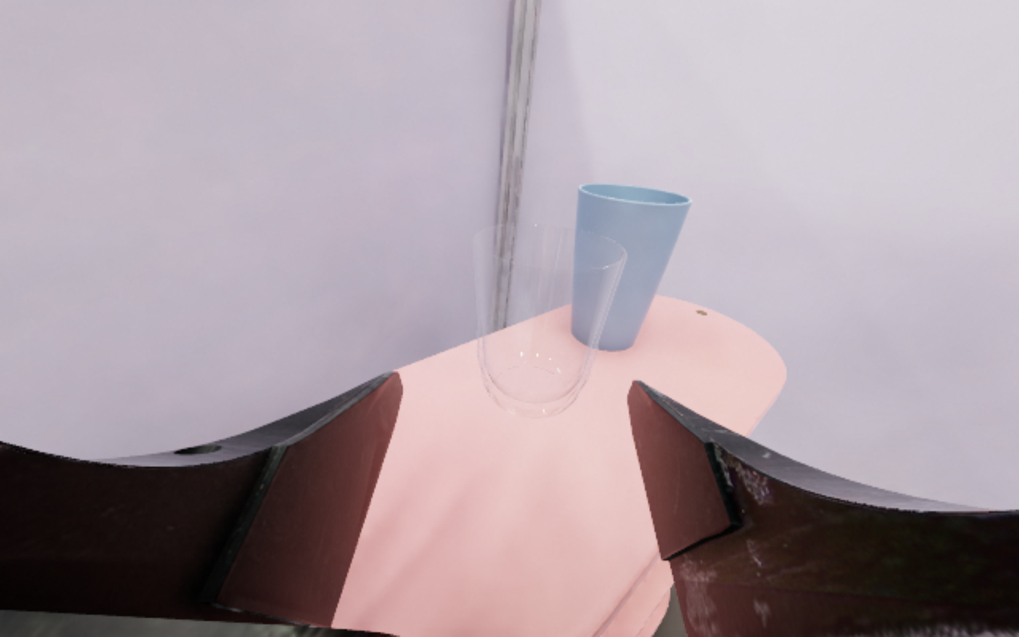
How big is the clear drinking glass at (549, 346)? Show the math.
Real span ≈ 11.9 cm
Opposite edges: (549, 224), (549, 416)
Apparent span = 416 - 224 = 192 px
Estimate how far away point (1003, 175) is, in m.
0.41
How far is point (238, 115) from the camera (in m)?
0.30
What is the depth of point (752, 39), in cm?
46.8
